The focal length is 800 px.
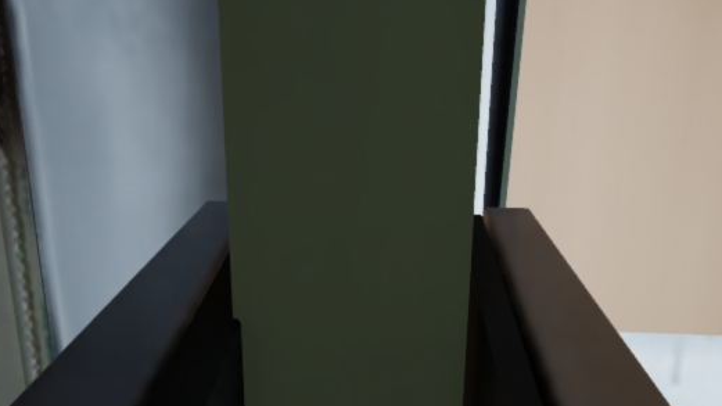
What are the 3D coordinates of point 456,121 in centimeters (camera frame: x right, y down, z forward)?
(0.6, -0.5, 4.7)

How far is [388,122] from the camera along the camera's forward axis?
47 millimetres

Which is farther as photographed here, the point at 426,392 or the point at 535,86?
the point at 535,86

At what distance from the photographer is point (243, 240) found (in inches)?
1.97

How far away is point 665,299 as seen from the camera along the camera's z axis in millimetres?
231

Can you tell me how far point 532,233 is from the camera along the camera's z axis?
6.5 centimetres

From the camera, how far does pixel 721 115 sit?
0.702ft

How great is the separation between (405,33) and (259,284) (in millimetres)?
18

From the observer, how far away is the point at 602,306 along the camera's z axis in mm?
233

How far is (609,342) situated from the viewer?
0.047m

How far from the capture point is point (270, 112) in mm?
47

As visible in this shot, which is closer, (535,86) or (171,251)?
(171,251)

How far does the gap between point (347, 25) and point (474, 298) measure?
21mm

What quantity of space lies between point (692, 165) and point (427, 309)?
190 mm

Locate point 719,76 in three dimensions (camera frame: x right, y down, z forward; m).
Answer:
(0.097, -0.034, 0.211)

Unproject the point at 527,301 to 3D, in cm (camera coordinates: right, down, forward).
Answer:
(1.1, 0.7, 5.2)

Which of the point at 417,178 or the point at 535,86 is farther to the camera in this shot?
the point at 535,86

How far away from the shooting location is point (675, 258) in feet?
0.745
